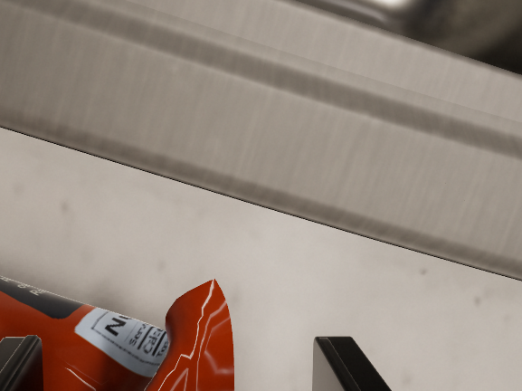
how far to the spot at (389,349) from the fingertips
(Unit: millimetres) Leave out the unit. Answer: 75
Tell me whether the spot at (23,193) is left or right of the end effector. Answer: left
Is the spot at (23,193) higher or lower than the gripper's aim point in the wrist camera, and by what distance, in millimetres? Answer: up 30
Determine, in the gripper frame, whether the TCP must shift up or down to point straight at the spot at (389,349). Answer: down
